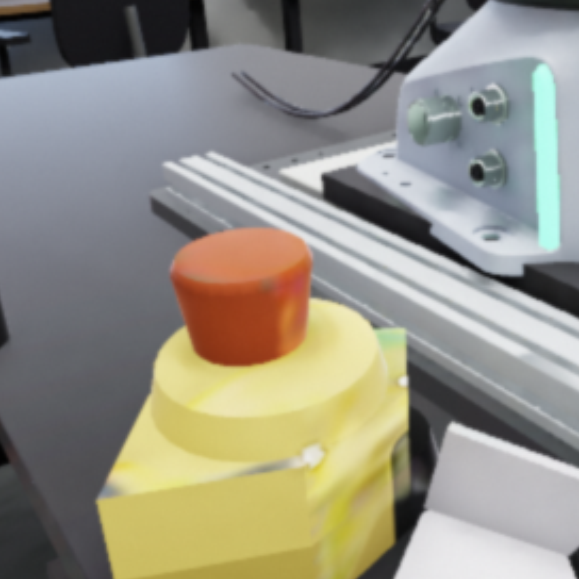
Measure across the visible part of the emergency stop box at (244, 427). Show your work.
Real size ≈ 8.1 cm
Edge pixels: (119, 456), (406, 392)
Apparent size = √((406 - 119)² + (456 - 392)²) = 294 px
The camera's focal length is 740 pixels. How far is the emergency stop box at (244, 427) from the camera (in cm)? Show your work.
Depth = focal length × real size / apparent size = 740 × 8.1 / 294 = 20.4 cm
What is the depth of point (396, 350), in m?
0.241
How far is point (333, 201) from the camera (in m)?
0.419
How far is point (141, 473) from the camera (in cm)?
19.0
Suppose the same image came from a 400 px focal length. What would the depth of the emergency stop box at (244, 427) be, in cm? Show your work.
Depth = focal length × real size / apparent size = 400 × 8.1 / 294 = 11.0 cm
